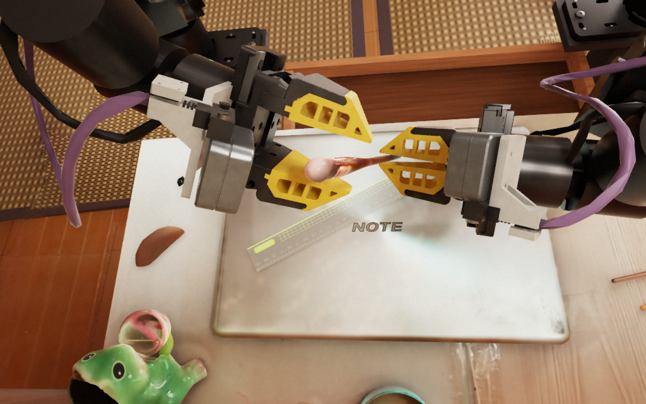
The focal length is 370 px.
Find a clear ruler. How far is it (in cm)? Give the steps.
Pixel: (359, 201)
Edge pixels: (318, 211), (330, 234)
Apparent span = √((330 − 318)² + (234 − 211)²) = 26 px
True span ≈ 3.0 cm
Depth = focal length × true span / apparent span = 370 × 3.0 / 26 = 42.7 cm
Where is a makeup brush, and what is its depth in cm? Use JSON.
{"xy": [318, 173], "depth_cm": 23.0}
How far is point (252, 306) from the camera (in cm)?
40.7
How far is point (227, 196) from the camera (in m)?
0.202
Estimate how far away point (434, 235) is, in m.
0.411
